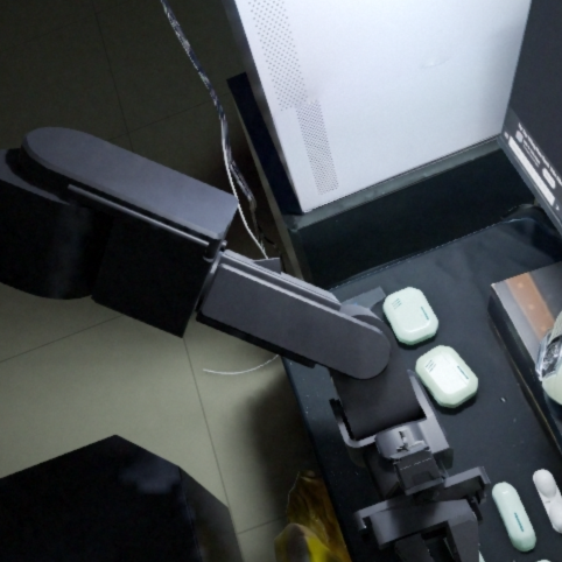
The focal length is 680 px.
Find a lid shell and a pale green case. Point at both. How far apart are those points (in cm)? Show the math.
Lid shell: at (517, 533), depth: about 59.0 cm
Pale green case: at (445, 372), depth: about 66.6 cm
Gap in the image plane: about 13.6 cm
Depth gap = 66.6 - 59.0 = 7.6 cm
Total distance = sqrt(gap in the image plane^2 + depth gap^2) = sqrt(13.6^2 + 7.6^2) = 15.6 cm
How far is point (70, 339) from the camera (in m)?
1.13
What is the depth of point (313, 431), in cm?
68.8
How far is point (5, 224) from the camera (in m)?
0.50
